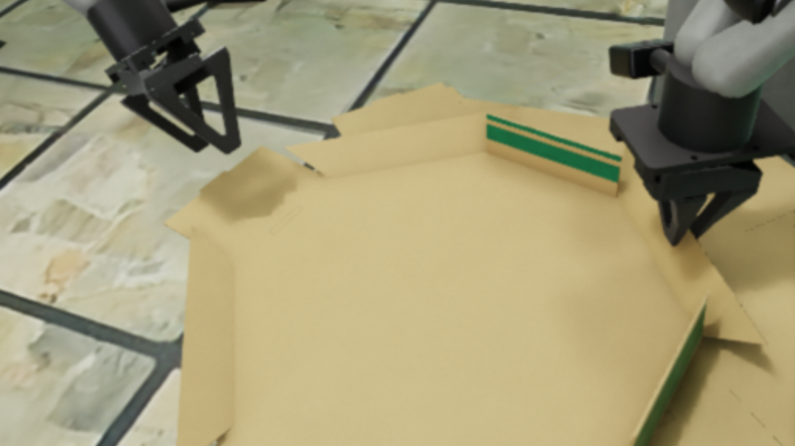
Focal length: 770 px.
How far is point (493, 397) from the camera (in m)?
0.49
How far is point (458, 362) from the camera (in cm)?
51.6
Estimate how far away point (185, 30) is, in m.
0.58
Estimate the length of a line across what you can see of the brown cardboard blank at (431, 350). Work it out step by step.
Real size ≈ 37.0 cm
Opposite edges: (180, 389), (740, 303)
Size in pixels = √((740 − 180)² + (389 − 303)²) = 567 px
